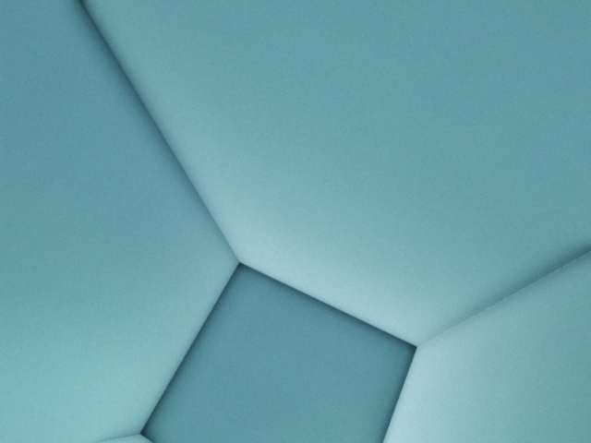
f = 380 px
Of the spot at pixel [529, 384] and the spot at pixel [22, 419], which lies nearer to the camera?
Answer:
spot at pixel [529, 384]
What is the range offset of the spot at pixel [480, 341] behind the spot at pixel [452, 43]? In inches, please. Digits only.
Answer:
3.8
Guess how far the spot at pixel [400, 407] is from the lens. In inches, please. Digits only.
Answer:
11.4
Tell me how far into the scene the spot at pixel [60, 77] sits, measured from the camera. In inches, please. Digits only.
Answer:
5.2
